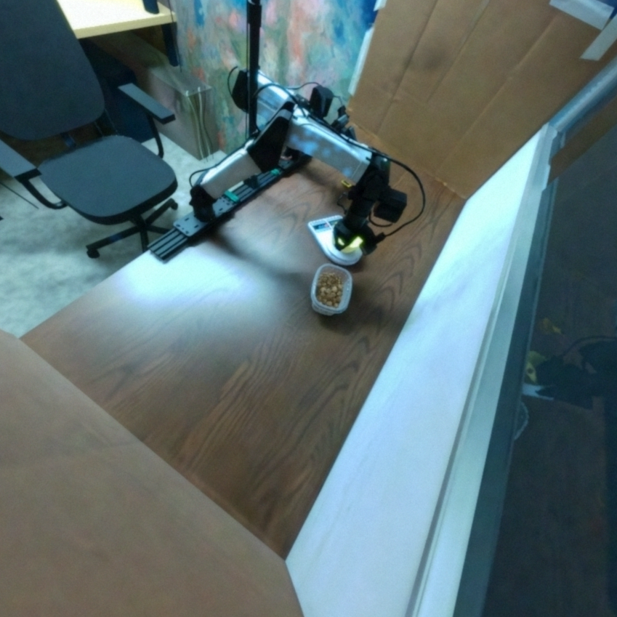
**Question:** If I drew a straight line from the surface at 289,160 to the surface at 527,94, how long would it be, in centimetres? Roughly is fine. Use a full sentence.
**Answer:** A straight line from the surface at 289,160 to the surface at 527,94 would be 93 cm long.

**Question:** Quick one: depth of the surface at 582,396, in centimetres? Roughly is fine. Use a full sentence.
**Answer:** The distance from the camera to the surface at 582,396 is 27 cm.

**Question:** Verify: the surface at 289,160 has smaller depth from the camera than the surface at 195,458.
**Answer:** no

**Question:** How far apart, point to point, are the surface at 119,262 and the surface at 582,396, in centimetres? Roughly is fine. Reply in plain English.
**Answer:** Straight-line distance, the surface at 119,262 to the surface at 582,396: 191 cm.

**Question:** Work out which of the surface at 464,371 and the surface at 119,262 is closer to the camera. Use a full sentence.
**Answer:** When the surface at 464,371 and the surface at 119,262 are compared by distance to the camera, the closer is the surface at 464,371.

**Question:** How far is the surface at 527,94 from where the picture was taken, in centimetres? Roughly is fine. Use a full sentence.
**Answer:** The distance from the camera to the surface at 527,94 comes out to 88 cm.

**Question:** If I'm looking through this camera, how far away is the surface at 400,472, in centimetres? Roughly is fine. Use a full sentence.
**Answer:** The surface at 400,472 appears at a camera distance of 38 cm.

